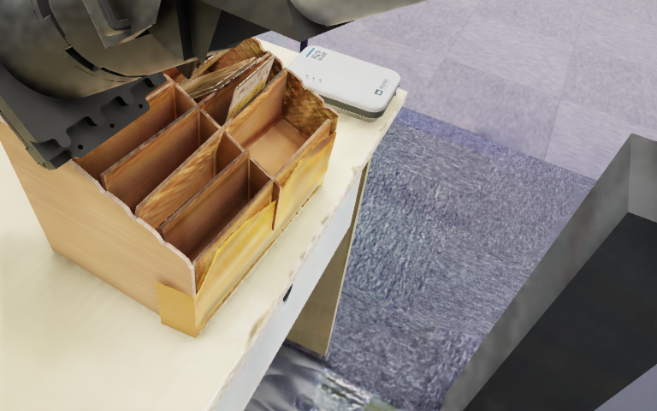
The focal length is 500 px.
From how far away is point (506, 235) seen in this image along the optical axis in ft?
4.932

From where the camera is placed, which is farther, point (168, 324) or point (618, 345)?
point (618, 345)

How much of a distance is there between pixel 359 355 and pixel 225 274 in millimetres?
889

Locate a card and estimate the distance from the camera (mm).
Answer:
[238,100], 370 mm

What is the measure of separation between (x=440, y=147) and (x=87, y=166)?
1533 millimetres

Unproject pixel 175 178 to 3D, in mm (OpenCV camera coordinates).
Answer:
(-102, -18, 335)

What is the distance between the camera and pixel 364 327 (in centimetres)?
124.4

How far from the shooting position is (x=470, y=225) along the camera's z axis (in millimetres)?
1513

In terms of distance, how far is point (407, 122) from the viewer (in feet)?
5.975

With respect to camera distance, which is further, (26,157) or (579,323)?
(579,323)

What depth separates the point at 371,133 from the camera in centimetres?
56.6

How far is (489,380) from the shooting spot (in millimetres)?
782

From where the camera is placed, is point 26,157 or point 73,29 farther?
point 26,157

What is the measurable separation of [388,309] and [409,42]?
1.369 meters

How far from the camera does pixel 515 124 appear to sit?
189.2cm

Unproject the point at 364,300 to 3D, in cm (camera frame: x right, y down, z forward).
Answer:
(9.1, 24.5, 129.5)

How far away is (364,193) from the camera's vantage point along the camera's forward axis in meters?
1.553

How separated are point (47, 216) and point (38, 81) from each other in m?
0.194
